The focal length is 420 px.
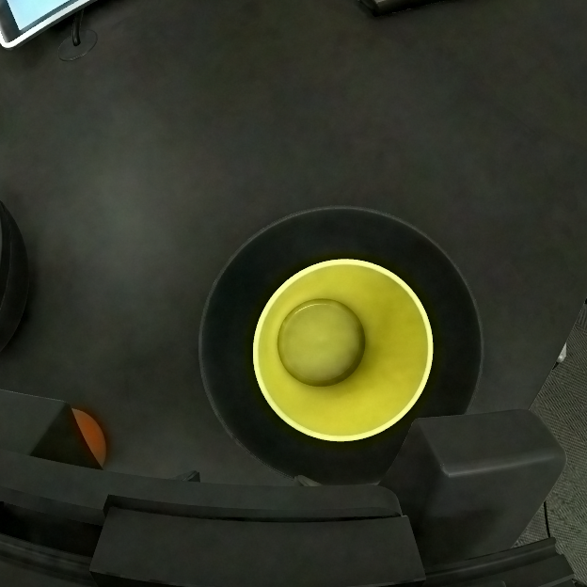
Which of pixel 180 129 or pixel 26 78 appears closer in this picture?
pixel 180 129

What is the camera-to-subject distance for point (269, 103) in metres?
0.357

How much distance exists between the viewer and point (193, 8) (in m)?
0.395

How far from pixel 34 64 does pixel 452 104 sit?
0.482m

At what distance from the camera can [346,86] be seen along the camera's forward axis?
0.360 metres

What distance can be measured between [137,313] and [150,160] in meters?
0.139

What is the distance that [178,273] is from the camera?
0.320 metres

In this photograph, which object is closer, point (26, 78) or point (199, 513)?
point (199, 513)

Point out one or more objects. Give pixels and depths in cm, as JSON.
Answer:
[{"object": "yellow cup", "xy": [322, 363], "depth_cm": 25.4}]

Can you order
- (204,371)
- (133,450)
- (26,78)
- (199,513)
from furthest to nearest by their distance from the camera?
(26,78)
(133,450)
(204,371)
(199,513)

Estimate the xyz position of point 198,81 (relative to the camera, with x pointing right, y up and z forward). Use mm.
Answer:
(-91, 207, 366)

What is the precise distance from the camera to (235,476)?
283 mm

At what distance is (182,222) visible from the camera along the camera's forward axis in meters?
0.330

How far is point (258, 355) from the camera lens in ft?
0.564

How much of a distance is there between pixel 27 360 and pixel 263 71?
0.347 metres

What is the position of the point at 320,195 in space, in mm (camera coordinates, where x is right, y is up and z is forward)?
(22, 80, 333)

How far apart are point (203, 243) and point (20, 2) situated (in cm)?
42.2

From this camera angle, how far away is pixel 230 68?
36.9cm
